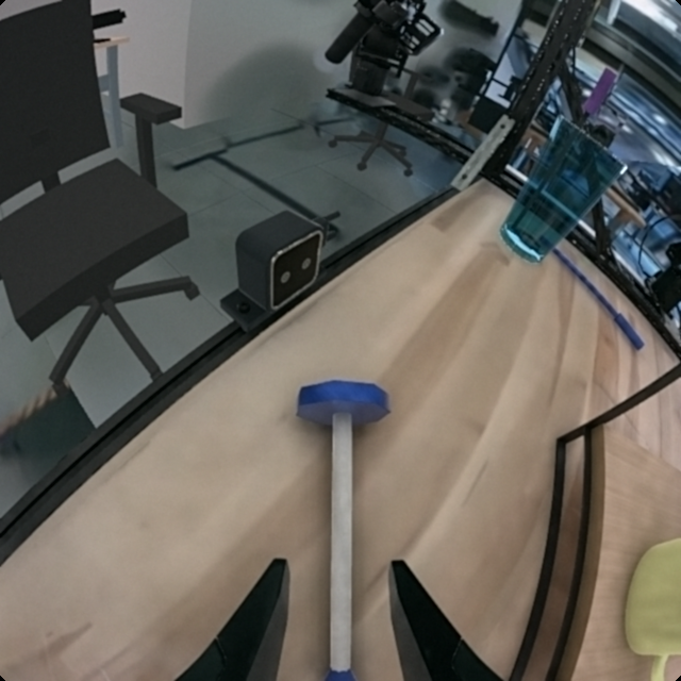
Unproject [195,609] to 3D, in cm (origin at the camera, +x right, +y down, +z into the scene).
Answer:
(-6.6, 12.1, 10.3)

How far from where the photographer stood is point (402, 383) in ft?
0.650

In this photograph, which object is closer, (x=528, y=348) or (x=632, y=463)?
(x=632, y=463)

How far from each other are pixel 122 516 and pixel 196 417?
2.58 inches

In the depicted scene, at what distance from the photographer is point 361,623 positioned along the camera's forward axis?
116mm

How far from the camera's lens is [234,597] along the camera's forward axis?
0.367 feet

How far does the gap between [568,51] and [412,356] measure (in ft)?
1.551

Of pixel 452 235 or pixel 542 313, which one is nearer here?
pixel 542 313

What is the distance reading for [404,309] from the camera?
234mm

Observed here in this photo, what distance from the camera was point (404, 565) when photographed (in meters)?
0.079

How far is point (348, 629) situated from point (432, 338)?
18.5cm

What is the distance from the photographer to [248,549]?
12.7cm

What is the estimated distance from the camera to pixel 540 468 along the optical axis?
0.185 metres

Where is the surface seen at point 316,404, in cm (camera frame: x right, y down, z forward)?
(-1.0, 2.8, 14.0)

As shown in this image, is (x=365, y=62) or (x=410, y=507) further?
(x=365, y=62)

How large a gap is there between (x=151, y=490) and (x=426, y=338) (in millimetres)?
192

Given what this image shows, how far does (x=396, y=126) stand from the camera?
1.569ft

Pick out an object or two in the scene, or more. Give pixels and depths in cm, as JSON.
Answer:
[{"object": "blue disc-ended rod", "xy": [334, 396], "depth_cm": 13.4}, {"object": "teal clear cup", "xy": [560, 187], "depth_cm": 24.8}, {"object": "purple-handled utensil", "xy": [605, 80], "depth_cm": 16.7}, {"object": "wooden shelf", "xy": [617, 517], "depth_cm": 12.9}]
